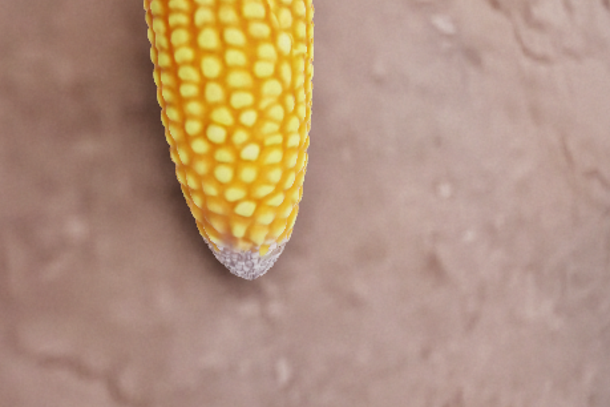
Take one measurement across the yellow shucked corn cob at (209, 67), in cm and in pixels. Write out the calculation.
Real span ≈ 4.6 cm
Edges: (154, 67), (313, 67)
Span in pixels = 313 - 154 = 159 px
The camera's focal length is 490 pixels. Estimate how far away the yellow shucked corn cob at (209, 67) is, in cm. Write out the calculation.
Depth = focal length × real span / span in pixels = 490 × 4.6 / 159 = 14.2 cm
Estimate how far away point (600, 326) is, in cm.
24.5
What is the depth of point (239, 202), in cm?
14.3
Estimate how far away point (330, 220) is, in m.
0.195
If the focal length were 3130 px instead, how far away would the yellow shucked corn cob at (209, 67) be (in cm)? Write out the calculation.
Depth = focal length × real span / span in pixels = 3130 × 4.6 / 159 = 90.6 cm
